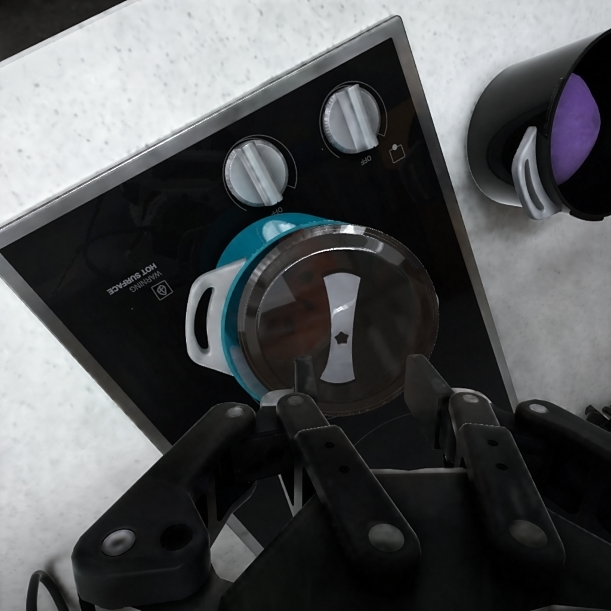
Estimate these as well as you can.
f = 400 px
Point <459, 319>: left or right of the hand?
right

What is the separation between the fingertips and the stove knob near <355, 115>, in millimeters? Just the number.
171

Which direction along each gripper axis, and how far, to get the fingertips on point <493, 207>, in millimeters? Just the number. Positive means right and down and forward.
(143, -63, 186)

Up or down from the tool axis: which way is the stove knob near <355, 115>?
up

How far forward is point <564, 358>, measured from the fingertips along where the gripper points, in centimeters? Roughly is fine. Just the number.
23

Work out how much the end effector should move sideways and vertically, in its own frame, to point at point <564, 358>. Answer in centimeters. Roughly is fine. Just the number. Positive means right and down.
(26, 9)

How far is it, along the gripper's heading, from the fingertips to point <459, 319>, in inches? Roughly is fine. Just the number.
7

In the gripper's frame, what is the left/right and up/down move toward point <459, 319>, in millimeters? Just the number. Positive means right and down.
(122, 34)

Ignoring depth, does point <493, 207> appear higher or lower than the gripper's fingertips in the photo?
higher

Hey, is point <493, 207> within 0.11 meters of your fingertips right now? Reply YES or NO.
NO

